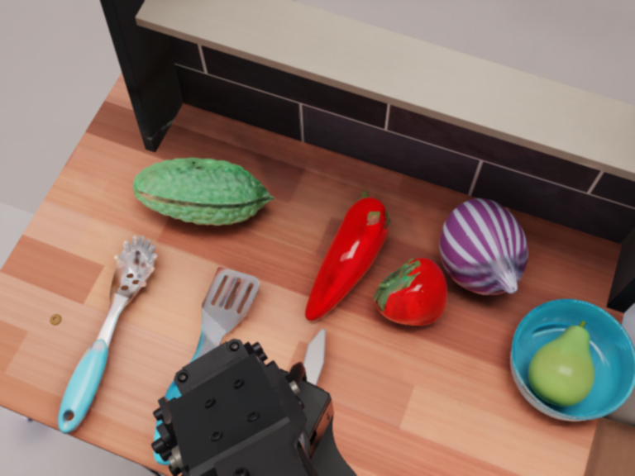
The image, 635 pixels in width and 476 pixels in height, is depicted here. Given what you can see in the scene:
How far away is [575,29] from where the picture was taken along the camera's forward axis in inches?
49.27

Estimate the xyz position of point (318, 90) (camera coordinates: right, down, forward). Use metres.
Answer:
(0.001, -0.093, 0.486)

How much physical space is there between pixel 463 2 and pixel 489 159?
87.7 centimetres

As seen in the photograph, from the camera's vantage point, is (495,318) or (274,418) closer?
(274,418)

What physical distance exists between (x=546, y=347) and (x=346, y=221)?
14.4 centimetres

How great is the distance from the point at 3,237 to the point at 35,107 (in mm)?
225

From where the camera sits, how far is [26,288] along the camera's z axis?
1.662 feet

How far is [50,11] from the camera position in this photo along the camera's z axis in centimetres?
128.2

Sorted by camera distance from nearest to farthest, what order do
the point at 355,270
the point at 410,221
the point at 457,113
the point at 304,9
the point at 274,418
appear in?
1. the point at 274,418
2. the point at 457,113
3. the point at 304,9
4. the point at 355,270
5. the point at 410,221

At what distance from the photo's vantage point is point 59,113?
1.197m

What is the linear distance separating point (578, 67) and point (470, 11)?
0.646 ft

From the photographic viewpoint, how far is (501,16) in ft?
4.150

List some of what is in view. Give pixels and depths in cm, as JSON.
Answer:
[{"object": "green bitter melon", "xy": [212, 185], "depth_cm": 48.4}, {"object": "red chili pepper", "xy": [340, 276], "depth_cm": 48.1}, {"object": "red strawberry", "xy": [420, 277], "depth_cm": 46.0}, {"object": "pasta spoon", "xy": [87, 369], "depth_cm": 46.9}, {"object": "spatula", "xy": [217, 322], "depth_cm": 49.0}, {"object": "green pear", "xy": [568, 368], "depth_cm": 43.8}]

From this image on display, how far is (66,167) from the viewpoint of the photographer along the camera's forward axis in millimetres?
544

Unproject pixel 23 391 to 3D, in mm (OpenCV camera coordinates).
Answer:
(-183, 95, 478)

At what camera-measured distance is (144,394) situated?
0.476 m

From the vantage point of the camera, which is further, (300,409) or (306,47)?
(306,47)

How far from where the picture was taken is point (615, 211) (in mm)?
481
